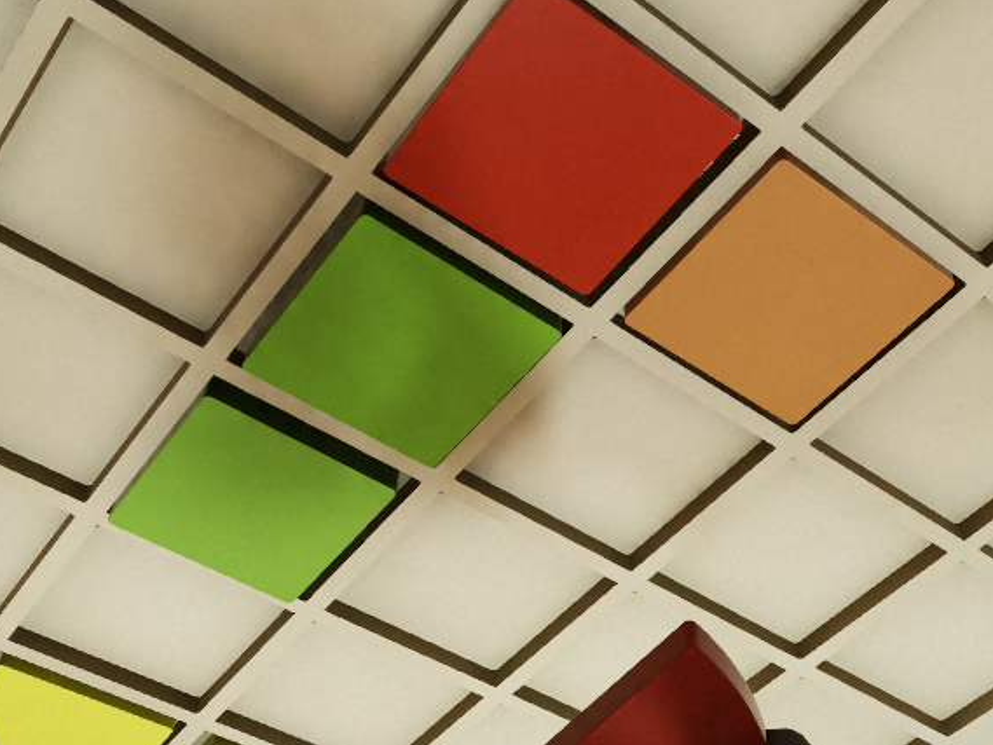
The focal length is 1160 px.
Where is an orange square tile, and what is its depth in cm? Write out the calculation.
Pixel: (821, 262)
Endpoints: (710, 375), (870, 212)
Apparent size = √((870 − 710)² + (375 − 212)²) = 228 px
Physical size ≈ 2.5 cm
Depth = focal length × physical size ÷ apparent size = 1160 × 2.5 ÷ 228 = 12.7 cm
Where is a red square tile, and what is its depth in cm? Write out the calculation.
Pixel: (602, 154)
Endpoints: (455, 64), (660, 217)
Apparent size = √((660 − 455)² + (217 − 64)²) = 256 px
Physical size ≈ 2.5 cm
Depth = focal length × physical size ÷ apparent size = 1160 × 2.5 ÷ 256 = 11.3 cm
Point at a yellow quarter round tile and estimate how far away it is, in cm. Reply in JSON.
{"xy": [61, 719], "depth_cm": 15.9}
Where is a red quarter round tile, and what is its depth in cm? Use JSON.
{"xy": [690, 717], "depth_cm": 9.8}
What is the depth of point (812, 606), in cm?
15.5
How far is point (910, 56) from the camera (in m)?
0.110
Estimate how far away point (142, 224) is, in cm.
11.9
